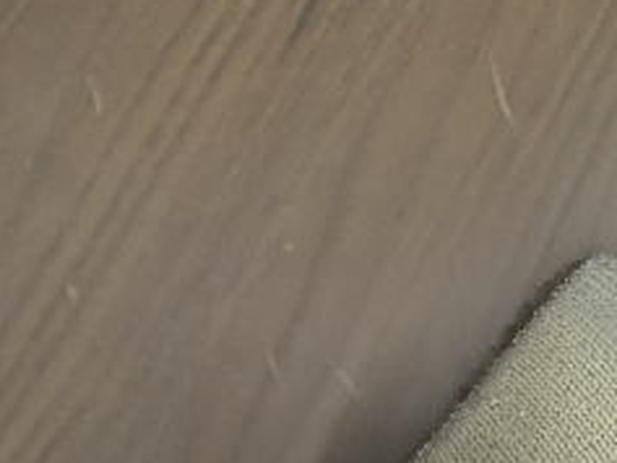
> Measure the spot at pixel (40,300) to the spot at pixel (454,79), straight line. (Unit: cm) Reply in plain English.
The segment joining the spot at pixel (40,300) and the spot at pixel (454,79) has a length of 9.8 cm.
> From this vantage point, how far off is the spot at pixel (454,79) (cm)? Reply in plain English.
From the lens, the spot at pixel (454,79) is about 18.4 cm away.
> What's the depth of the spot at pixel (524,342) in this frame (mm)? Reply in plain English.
The depth of the spot at pixel (524,342) is 154 mm.
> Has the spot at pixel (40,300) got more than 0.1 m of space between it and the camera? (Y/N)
Y
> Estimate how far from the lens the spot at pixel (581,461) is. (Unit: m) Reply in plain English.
The spot at pixel (581,461) is at a depth of 0.143 m.
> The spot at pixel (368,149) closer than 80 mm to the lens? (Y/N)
N
